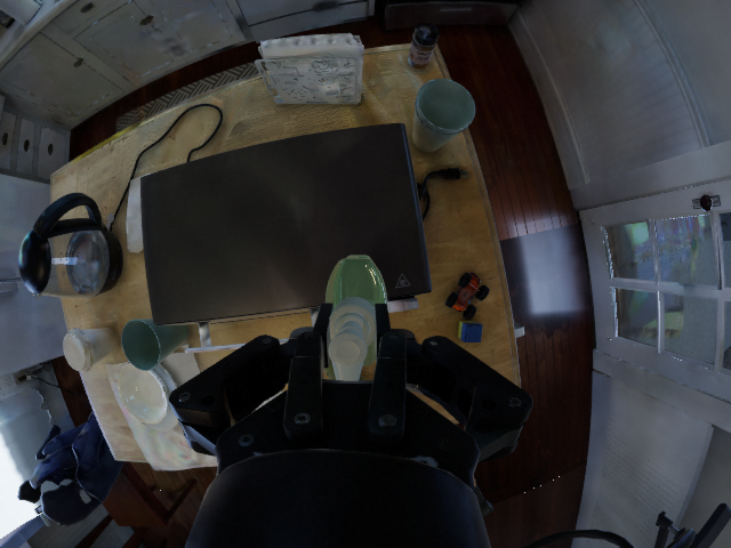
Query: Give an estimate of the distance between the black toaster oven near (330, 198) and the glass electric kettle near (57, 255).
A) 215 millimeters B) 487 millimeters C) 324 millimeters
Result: B
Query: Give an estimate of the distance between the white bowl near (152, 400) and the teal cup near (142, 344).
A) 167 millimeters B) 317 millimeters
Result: A
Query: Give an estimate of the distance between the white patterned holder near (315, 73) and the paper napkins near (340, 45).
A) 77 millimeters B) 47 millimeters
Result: A
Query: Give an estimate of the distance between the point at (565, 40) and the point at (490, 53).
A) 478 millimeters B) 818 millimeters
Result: A
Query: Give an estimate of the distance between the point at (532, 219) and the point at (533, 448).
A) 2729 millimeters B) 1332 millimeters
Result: B
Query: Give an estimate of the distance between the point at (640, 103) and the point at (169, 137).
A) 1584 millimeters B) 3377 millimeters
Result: A
